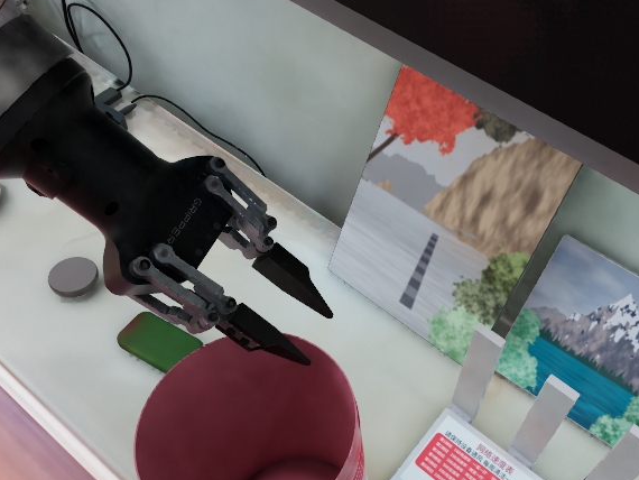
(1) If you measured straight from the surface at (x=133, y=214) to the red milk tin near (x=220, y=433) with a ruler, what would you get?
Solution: 8.5 inches
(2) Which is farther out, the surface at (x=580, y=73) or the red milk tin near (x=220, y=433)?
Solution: the red milk tin near (x=220, y=433)
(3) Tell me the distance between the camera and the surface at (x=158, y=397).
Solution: 15.7 inches
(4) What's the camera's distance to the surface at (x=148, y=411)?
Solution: 15.4 inches
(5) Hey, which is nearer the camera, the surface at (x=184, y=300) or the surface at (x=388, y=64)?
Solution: the surface at (x=184, y=300)
